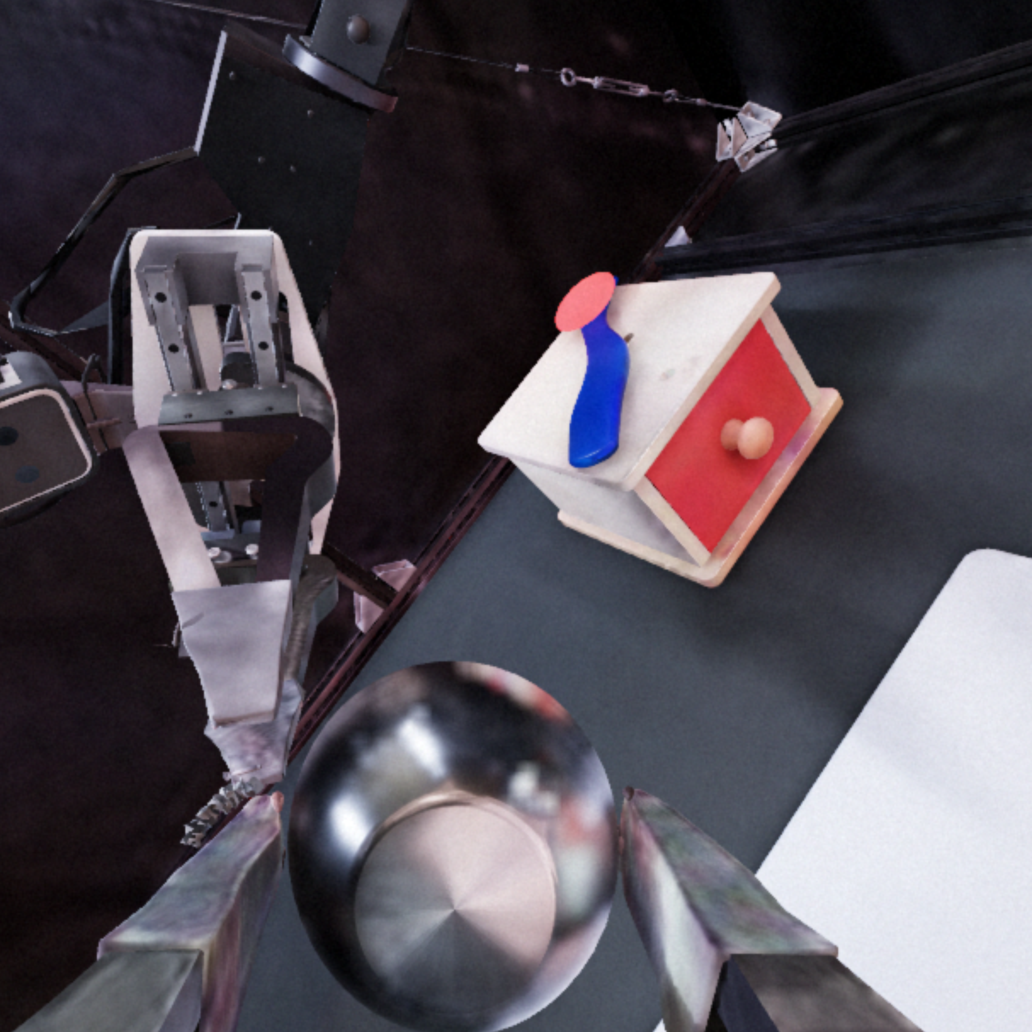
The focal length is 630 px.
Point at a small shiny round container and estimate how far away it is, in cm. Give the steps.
Position in the image: (480, 874)
Edge pixels: (287, 849), (618, 849)
Size in the image = 618 - 287 = 331 px
Real size ~ 4.5 cm
Distance from the camera = focal length * real size / size in the image = 630 * 4.5 / 331 = 8.6 cm
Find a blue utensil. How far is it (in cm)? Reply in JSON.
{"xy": [597, 412], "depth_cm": 34.9}
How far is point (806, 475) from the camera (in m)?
0.383
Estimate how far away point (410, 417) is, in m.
0.566
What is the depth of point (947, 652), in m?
0.273
